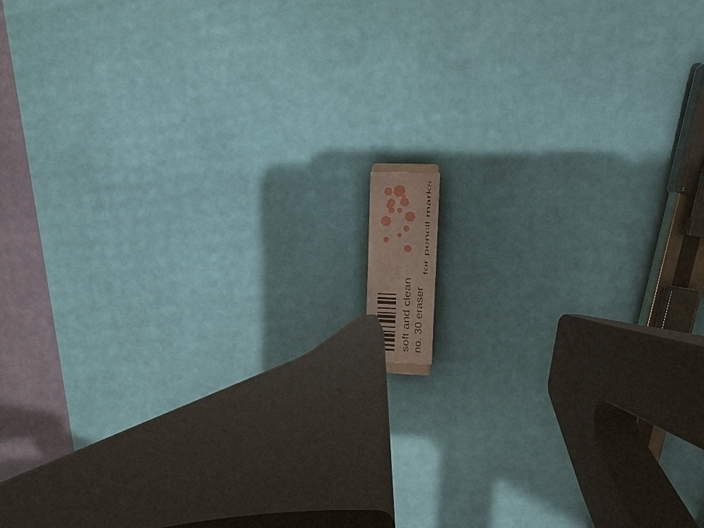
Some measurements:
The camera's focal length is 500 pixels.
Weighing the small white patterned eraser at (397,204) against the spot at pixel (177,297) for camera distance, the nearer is the small white patterned eraser at (397,204).
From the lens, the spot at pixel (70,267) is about 6 inches away.
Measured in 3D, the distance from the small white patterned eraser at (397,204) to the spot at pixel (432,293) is 1 inch.
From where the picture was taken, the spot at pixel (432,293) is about 5 inches away.
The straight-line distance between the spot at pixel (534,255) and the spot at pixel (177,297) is 4 inches.
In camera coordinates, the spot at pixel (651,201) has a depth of 5 inches.
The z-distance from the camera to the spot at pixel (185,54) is 5 inches.
